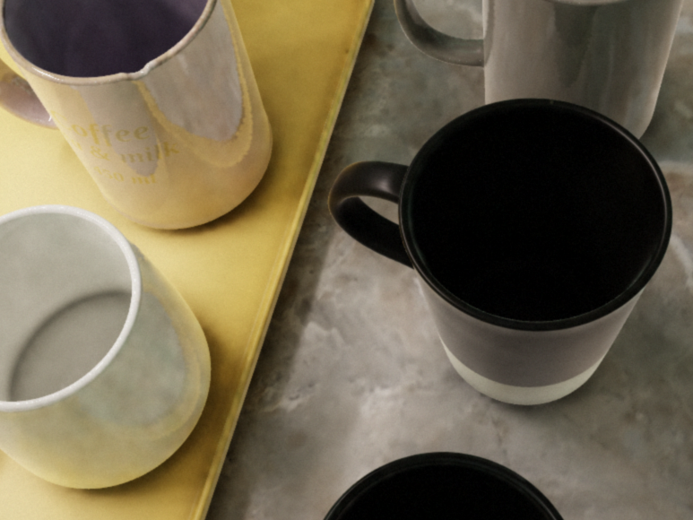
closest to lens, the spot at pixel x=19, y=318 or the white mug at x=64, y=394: the white mug at x=64, y=394
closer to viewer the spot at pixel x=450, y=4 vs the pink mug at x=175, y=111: the pink mug at x=175, y=111
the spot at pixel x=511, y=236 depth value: 16.9 inches
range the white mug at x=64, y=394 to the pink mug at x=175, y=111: 4.6 inches
